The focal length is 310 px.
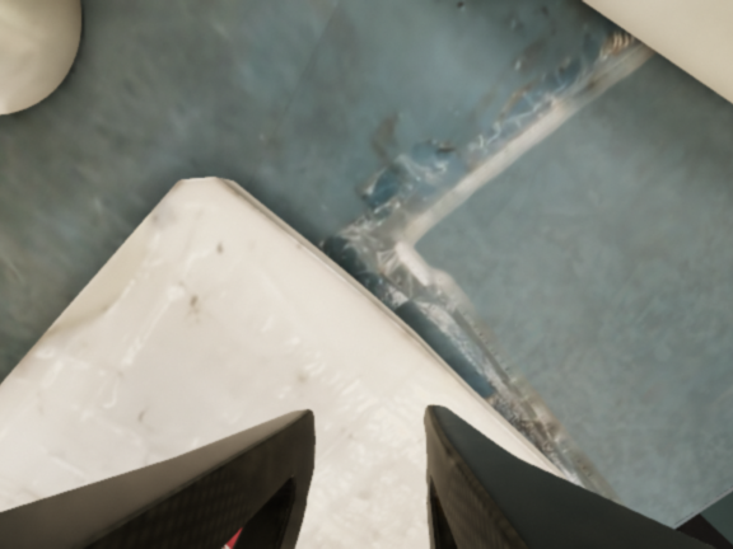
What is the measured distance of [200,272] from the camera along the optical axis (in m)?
0.133

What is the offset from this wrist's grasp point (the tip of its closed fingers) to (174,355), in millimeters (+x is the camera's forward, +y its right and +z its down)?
(67, -81, -3)

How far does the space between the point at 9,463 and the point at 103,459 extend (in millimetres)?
39

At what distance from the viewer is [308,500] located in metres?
0.155

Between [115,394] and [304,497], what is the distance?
4.85 inches

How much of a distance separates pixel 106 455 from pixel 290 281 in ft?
0.384

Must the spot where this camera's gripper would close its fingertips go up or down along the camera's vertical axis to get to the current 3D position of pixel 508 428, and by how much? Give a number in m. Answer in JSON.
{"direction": "down", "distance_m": 0.039}

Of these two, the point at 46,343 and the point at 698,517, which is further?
the point at 698,517

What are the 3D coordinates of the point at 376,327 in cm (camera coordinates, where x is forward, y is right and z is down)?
(13.5, 0.5, 2.3)

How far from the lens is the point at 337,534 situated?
6.24 inches

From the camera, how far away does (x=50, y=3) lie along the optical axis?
4.65 inches

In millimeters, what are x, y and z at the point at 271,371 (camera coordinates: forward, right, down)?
(141, -40, 43)

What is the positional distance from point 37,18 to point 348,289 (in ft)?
0.454

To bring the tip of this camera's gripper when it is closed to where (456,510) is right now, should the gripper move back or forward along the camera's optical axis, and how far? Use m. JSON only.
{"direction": "back", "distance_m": 0.038}

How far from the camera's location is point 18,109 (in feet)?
0.447

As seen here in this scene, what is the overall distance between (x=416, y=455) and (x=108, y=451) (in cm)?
13.9

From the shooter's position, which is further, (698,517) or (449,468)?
(698,517)

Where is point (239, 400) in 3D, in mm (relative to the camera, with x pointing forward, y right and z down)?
(145, -55, 56)

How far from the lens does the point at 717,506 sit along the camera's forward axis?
3.421 ft

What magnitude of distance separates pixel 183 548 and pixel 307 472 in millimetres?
40

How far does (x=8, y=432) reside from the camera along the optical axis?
0.151 m

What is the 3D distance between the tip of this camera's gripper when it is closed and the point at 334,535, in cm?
12.8

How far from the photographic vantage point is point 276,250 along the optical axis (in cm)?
13.0

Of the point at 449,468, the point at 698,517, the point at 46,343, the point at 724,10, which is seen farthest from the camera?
the point at 698,517

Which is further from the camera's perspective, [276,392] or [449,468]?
[276,392]

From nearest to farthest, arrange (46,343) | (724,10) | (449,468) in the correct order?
(449,468)
(724,10)
(46,343)

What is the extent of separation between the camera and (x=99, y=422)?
0.149 metres
